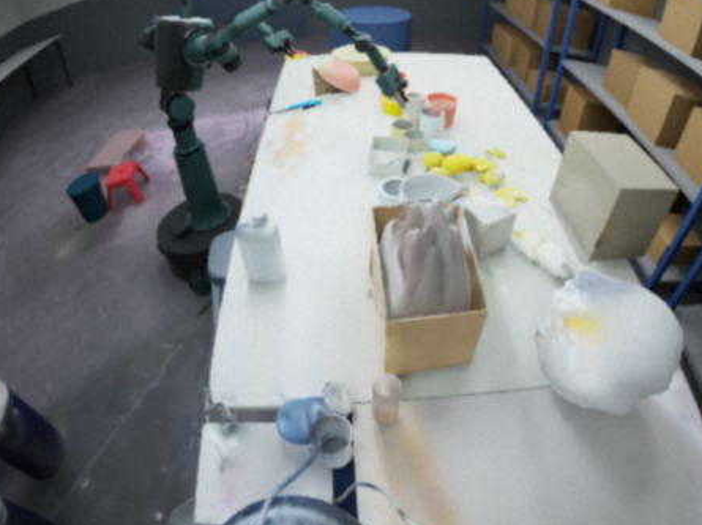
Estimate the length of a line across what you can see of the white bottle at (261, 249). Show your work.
Real span ≈ 10.7 cm
Endpoints: (241, 253), (282, 245)
Span in the image = √((282 − 241)² + (253 − 245)²) = 42 px
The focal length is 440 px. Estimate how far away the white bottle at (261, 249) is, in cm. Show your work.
Distance from the camera = focal length × real span / span in the image = 440 × 10.7 / 42 = 112.1 cm
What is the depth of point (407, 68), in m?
2.121
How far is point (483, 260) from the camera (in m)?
1.214
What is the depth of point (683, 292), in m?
1.873
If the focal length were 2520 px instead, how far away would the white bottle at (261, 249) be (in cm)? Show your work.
Distance from the camera = focal length × real span / span in the image = 2520 × 10.7 / 42 = 642.0 cm
